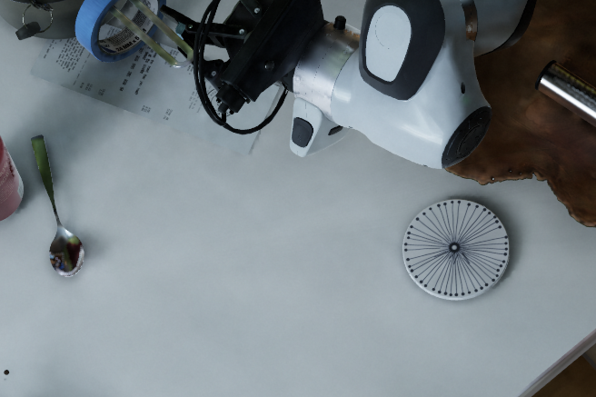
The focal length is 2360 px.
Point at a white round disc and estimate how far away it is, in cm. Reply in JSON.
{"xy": [453, 239], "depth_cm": 226.7}
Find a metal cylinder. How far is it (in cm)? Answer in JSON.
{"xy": [554, 82], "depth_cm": 228.6}
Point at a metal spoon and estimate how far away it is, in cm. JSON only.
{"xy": [73, 257], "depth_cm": 228.9}
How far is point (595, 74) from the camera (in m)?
2.312
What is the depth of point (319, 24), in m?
2.190
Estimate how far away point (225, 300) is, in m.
2.267
